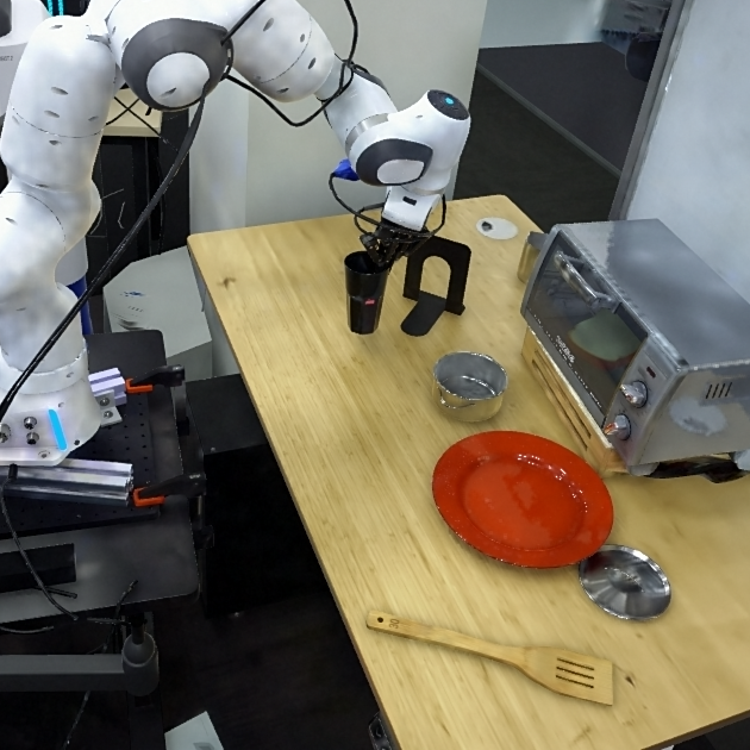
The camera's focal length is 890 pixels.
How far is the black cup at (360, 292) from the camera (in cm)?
147.6
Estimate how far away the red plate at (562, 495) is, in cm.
121.8
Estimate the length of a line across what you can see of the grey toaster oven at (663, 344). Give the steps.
Physical size ≈ 29.2 cm
Edge pixels: (594, 418), (724, 279)
Size in pixels = √((724 − 594)² + (418 − 279)²) = 190 px
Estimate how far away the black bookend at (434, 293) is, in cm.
163.6
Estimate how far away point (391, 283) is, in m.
1.742
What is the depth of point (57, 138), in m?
1.006
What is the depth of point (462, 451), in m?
1.344
